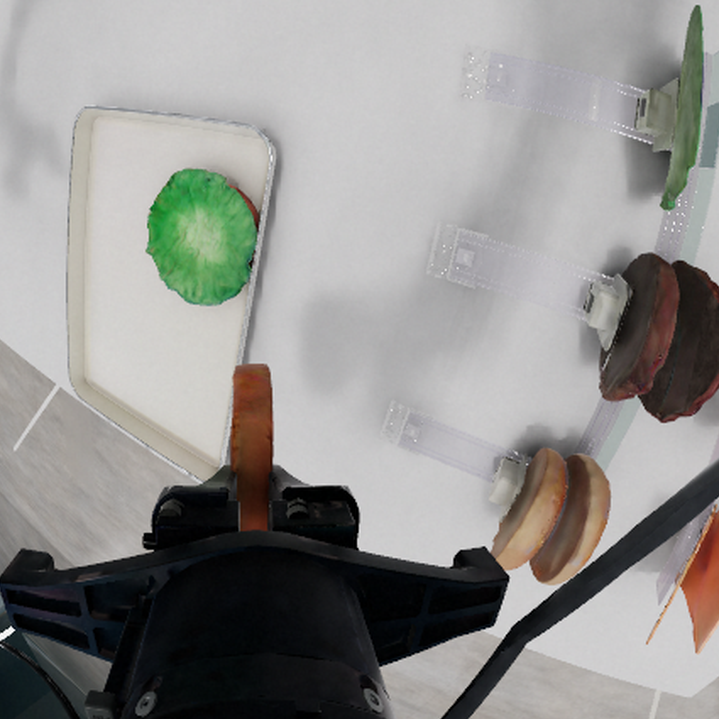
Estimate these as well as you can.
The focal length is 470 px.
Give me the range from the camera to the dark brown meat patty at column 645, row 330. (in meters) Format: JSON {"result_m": 0.216}
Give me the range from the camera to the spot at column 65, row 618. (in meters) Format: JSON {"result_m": 0.097}
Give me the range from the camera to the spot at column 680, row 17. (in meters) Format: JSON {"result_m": 0.205}
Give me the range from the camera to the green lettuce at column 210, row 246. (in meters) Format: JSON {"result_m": 0.367}
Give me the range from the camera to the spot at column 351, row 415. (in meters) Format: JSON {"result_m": 0.406}
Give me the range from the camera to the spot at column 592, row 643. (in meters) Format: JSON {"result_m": 0.396}
